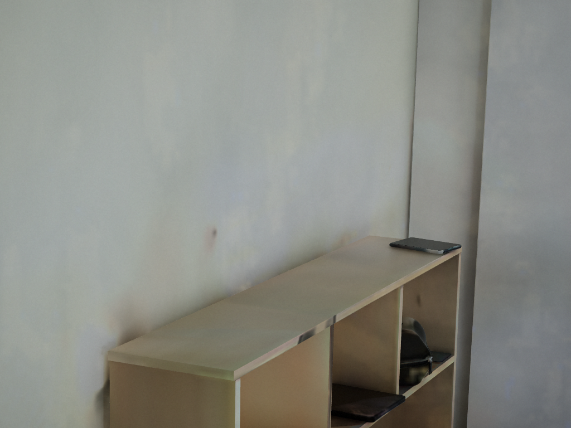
Question: which of the point at (286, 11) and the point at (383, 417) does the camera see from farther away
Reply in plain English.
Answer: It's the point at (383, 417).

Question: What's the z-distance of the dark rectangular slab at (426, 246) from the camera, in centimetres? Reply in plain English.
Answer: Looks like 322 centimetres.

Question: Work out how far the point at (179, 415) is from the camera's viewpoint. Use centimetres. Reply in plain English.
Answer: Estimated at 227 centimetres.

Question: distance from camera to the point at (297, 184), in centimetres? Reply in plain English.
Answer: Maybe 304 centimetres.

Question: the camera and the point at (312, 129) more than 200 centimetres apart? (yes/no)
Answer: yes

Question: Measure the straight-line distance from the point at (383, 417) to the dark rectangular slab at (426, 246). Use centimetres. Reply in plain English.
Answer: Around 50 centimetres.

